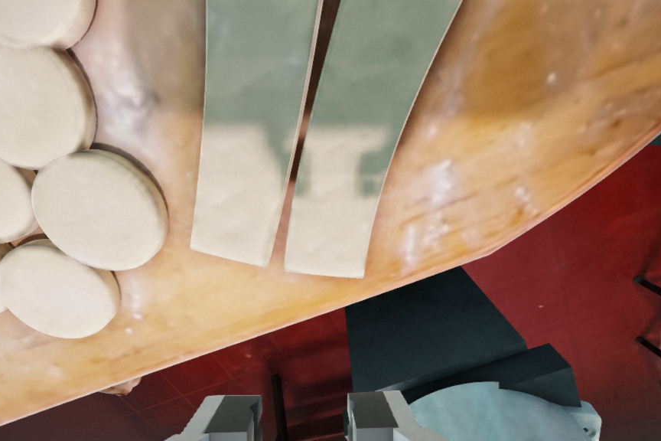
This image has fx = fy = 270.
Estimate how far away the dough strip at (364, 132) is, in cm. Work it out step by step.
True span ~ 4.6 cm
Opposite edges: (311, 113), (397, 144)
Apparent span = sqrt((397 - 311)**2 + (144 - 113)**2) = 91 px
Distance from the camera = focal length * true span / apparent span = 270 * 4.6 / 91 = 13.6 cm
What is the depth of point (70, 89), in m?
0.132
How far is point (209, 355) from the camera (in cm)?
116.3
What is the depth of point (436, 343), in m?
0.237
